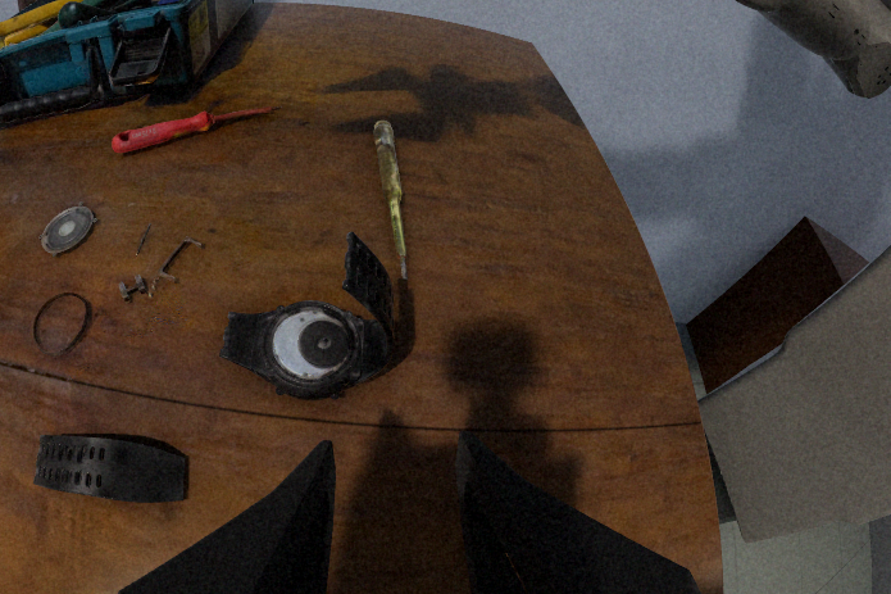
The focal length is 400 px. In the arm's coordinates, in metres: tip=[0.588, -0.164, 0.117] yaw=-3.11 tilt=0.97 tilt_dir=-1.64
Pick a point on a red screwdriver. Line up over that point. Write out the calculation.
Red screwdriver: at (137, 141)
Spot straight below the gripper: (371, 481)
Error right in the picture ≈ -0.183 m
Error up in the picture ≈ 0.211 m
Picture right, in the arm's axes = (cos(yaw), sin(yaw)) = (cos(-3.11), sin(-3.11)) = (-1.000, -0.032)
Picture up, in the arm's axes = (-sin(yaw), cos(yaw)) = (0.032, -1.000)
Move = error right × picture right + error up × picture up = -0.183 × (-1.000, -0.032) + 0.211 × (0.032, -1.000) = (0.190, -0.205) m
New position = tip + move = (0.588, -0.164) + (0.190, -0.205) = (0.778, -0.369) m
Distance to move = √(0.190² + (-0.205)²) = 0.280 m
Lined up before moving (within 0.02 m)? 0.280 ≥ 0.02, so no
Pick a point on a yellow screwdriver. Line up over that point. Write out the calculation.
Yellow screwdriver: at (385, 162)
Spot straight below the gripper: (371, 481)
Error right in the picture ≈ 0.004 m
Error up in the picture ≈ 0.198 m
Picture right, in the arm's axes = (cos(yaw), sin(yaw)) = (cos(-3.11), sin(-3.11)) = (-1.000, -0.032)
Picture up, in the arm's axes = (-sin(yaw), cos(yaw)) = (0.032, -1.000)
Move = error right × picture right + error up × picture up = 0.004 × (-1.000, -0.032) + 0.198 × (0.032, -1.000) = (0.002, -0.198) m
New position = tip + move = (0.588, -0.164) + (0.002, -0.198) = (0.590, -0.362) m
Distance to move = √(0.002² + (-0.198)²) = 0.198 m
Lined up before moving (within 0.02 m)? 0.198 ≥ 0.02, so no
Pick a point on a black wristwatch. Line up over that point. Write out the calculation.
Black wristwatch: at (245, 350)
Spot straight below the gripper: (371, 481)
Error right in the picture ≈ -0.059 m
Error up in the picture ≈ 0.053 m
Picture right, in the arm's axes = (cos(yaw), sin(yaw)) = (cos(-3.11), sin(-3.11)) = (-1.000, -0.032)
Picture up, in the arm's axes = (-sin(yaw), cos(yaw)) = (0.032, -1.000)
Move = error right × picture right + error up × picture up = -0.059 × (-1.000, -0.032) + 0.053 × (0.032, -1.000) = (0.061, -0.051) m
New position = tip + move = (0.588, -0.164) + (0.061, -0.051) = (0.649, -0.215) m
Distance to move = √(0.061² + (-0.051)²) = 0.080 m
Lined up before moving (within 0.02 m)? 0.080 ≥ 0.02, so no
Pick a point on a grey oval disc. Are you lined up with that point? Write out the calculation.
Grey oval disc: at (63, 223)
Spot straight below the gripper: (371, 481)
Error right in the picture ≈ -0.218 m
Error up in the picture ≈ 0.137 m
Picture right, in the arm's axes = (cos(yaw), sin(yaw)) = (cos(-3.11), sin(-3.11)) = (-1.000, -0.032)
Picture up, in the arm's axes = (-sin(yaw), cos(yaw)) = (0.032, -1.000)
Move = error right × picture right + error up × picture up = -0.218 × (-1.000, -0.032) + 0.137 × (0.032, -1.000) = (0.222, -0.130) m
New position = tip + move = (0.588, -0.164) + (0.222, -0.130) = (0.810, -0.294) m
Distance to move = √(0.222² + (-0.130)²) = 0.257 m
Lined up (within 0.02 m)? 0.257 ≥ 0.02, so no
